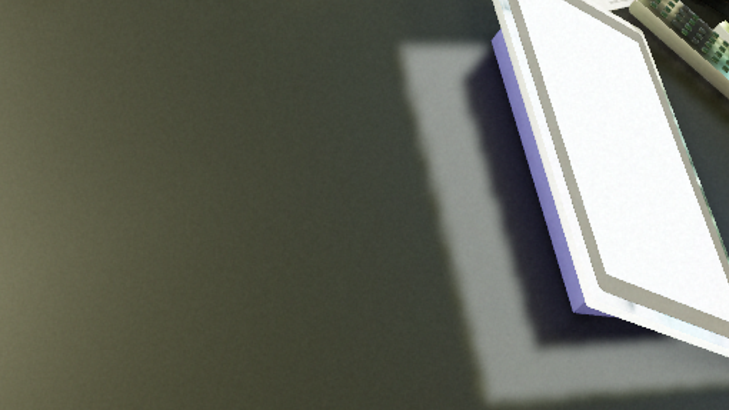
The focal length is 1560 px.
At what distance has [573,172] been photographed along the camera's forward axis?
36.86 inches

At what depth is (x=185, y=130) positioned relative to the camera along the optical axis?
0.873 meters

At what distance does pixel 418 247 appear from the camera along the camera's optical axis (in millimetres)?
911

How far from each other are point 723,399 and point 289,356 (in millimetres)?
308

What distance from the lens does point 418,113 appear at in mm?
987

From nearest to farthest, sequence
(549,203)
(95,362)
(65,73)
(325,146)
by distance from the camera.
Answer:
(95,362) < (65,73) < (325,146) < (549,203)

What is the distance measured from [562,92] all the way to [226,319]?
11.73 inches

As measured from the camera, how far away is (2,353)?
2.382ft

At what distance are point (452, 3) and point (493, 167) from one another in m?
0.147

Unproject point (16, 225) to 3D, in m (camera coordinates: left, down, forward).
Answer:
(0.172, 0.010, 0.775)

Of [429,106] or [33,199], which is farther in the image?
[429,106]

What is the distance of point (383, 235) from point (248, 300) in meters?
0.114

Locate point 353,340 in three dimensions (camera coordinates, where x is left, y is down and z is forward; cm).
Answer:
(0.6, 7.3, 84.1)

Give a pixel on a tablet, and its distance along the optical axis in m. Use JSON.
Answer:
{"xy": [578, 126], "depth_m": 0.976}

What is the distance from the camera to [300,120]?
927mm

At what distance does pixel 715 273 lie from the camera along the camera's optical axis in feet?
3.292

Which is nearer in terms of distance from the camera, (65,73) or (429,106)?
(65,73)

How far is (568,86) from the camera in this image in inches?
39.34
